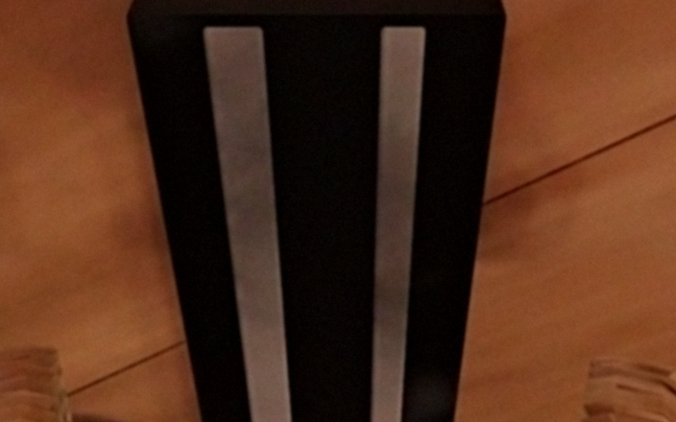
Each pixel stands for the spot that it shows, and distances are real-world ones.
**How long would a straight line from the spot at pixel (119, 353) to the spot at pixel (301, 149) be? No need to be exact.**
Around 10cm

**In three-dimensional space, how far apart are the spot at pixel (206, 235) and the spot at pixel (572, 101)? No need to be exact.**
Around 7cm

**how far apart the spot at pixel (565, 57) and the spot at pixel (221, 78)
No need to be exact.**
Around 7cm

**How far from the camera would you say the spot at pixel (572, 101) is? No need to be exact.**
Around 16cm

